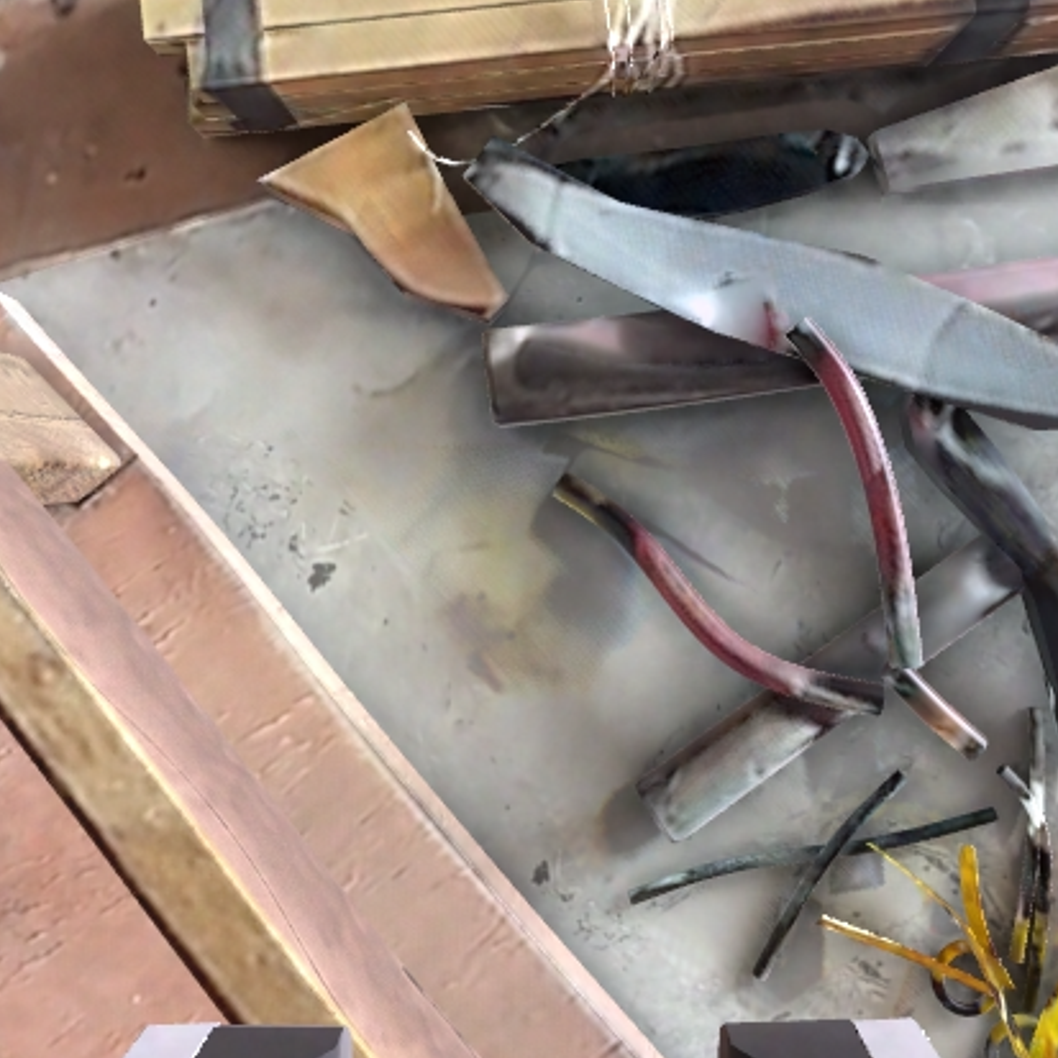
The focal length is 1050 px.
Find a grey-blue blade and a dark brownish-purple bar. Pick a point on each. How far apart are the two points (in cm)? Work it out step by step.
Grey-blue blade: pixel (885, 308), depth ≈ 33.0 cm
Dark brownish-purple bar: pixel (675, 362), depth ≈ 32.9 cm
Offset across the image ≈ 6.8 cm
Depth offset = 33.0 - 32.9 = 0.1 cm
Distance = √(offset across the image² + depth offset²) = √(6.8² + 0.1²) = 6.8 cm
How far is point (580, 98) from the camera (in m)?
0.355
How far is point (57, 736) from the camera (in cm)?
20.6
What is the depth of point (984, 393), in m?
0.329
